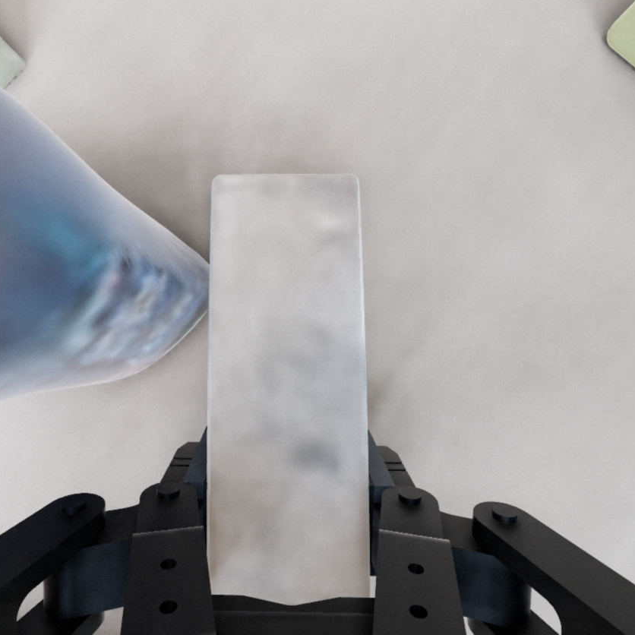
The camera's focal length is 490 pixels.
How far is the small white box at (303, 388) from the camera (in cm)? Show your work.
Physical size ≈ 3.7 cm
Opposite edges: (207, 390), (366, 388)
Size in pixels = √((366 − 207)² + (390 − 388)²) = 159 px
Depth = focal length × physical size / size in pixels = 490 × 3.7 / 159 = 11.4 cm
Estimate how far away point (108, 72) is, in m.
0.197
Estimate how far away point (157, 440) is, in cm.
18.0
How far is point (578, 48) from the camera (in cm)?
19.7
